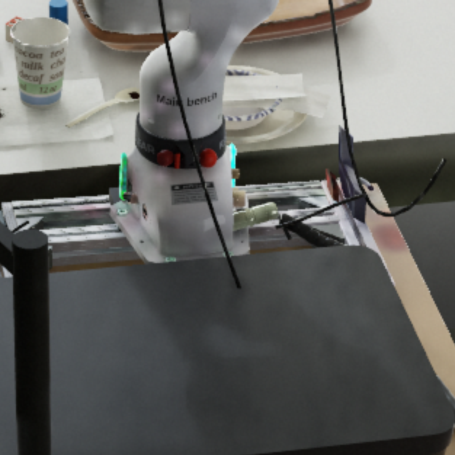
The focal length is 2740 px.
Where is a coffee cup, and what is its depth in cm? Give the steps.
Location: (48, 51)
Endpoints: (40, 17), (40, 109)
Apparent size = 109 − 17 = 92 px
Actual size ≈ 13.5 cm
Distance = focal length × actual size ÷ apparent size = 2740 × 13.5 ÷ 92 = 402.1 cm
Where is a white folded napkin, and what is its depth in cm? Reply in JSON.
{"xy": [250, 87], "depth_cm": 403.6}
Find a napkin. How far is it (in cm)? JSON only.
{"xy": [314, 98], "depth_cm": 404.4}
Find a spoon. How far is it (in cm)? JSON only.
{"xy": [130, 93], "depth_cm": 407.5}
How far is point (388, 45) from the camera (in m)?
4.24
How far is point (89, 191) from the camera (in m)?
3.94
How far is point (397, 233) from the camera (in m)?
3.79
